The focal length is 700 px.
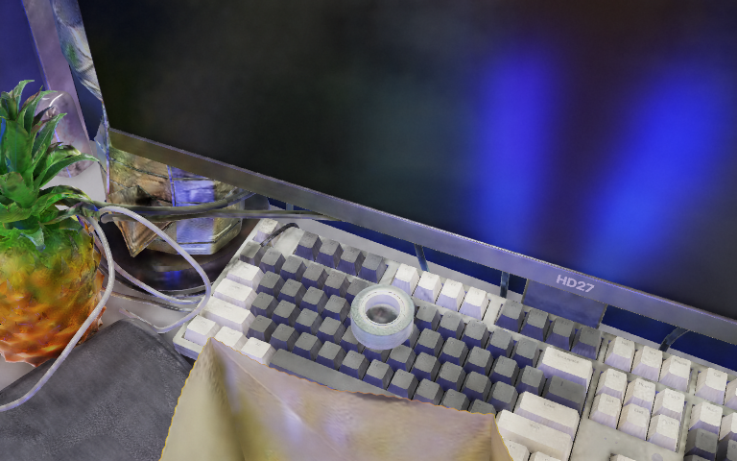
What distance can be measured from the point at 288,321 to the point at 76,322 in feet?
0.495

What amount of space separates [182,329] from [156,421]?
0.252ft

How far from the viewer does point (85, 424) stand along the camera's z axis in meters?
0.466

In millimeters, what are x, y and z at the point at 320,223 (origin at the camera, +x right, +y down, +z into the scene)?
(-46, -7, 664)

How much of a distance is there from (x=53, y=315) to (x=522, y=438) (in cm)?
32.7

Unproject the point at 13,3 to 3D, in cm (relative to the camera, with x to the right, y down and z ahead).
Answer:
(-31.3, -20.1, 61.6)

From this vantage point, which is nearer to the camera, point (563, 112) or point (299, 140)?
point (563, 112)

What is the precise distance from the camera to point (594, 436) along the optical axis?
0.456 metres

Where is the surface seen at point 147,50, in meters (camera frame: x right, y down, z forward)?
(-0.125, -0.102, 0.395)

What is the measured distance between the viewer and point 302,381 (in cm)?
20.3

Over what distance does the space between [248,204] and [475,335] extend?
0.806ft

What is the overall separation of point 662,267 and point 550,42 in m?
0.130

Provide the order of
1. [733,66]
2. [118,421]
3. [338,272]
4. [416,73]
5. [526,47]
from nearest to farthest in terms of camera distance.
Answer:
[733,66]
[526,47]
[416,73]
[118,421]
[338,272]

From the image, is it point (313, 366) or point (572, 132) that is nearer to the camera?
point (572, 132)

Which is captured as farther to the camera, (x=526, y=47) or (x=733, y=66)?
(x=526, y=47)

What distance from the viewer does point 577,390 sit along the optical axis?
470 millimetres

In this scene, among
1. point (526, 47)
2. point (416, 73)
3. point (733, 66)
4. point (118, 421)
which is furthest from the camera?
point (118, 421)

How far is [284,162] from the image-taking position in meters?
0.407

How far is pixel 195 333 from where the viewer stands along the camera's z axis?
0.513m

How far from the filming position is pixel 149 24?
0.382 m

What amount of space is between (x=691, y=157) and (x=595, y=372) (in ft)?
0.739

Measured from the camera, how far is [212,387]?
22.2 cm

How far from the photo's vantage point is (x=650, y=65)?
0.943 feet
